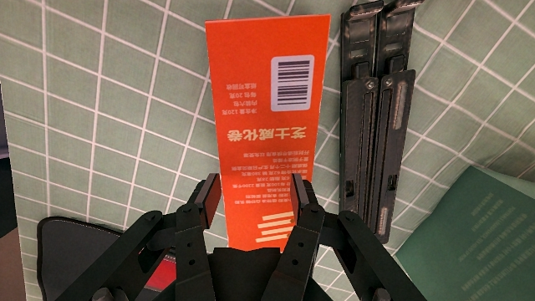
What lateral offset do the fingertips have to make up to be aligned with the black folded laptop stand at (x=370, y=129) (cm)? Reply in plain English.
Laterally, the black folded laptop stand at (x=370, y=129) lies away from the gripper tips by 11.1 cm right.
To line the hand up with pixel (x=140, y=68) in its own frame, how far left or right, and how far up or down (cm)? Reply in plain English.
The in-plane displacement from the gripper axis to pixel (x=140, y=68) amounts to 11.0 cm left and 8.1 cm up.
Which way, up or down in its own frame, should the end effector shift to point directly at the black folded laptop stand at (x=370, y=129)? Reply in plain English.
For pointing at the black folded laptop stand at (x=370, y=129), the required vertical shift in the gripper's own frame is up.
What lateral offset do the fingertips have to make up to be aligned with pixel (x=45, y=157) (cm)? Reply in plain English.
Laterally, pixel (x=45, y=157) lies away from the gripper tips by 24.3 cm left.
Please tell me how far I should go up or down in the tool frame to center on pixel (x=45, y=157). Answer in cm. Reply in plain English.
The up/down offset of pixel (x=45, y=157) from the tool axis, in gripper coordinates, is 1.2 cm down.
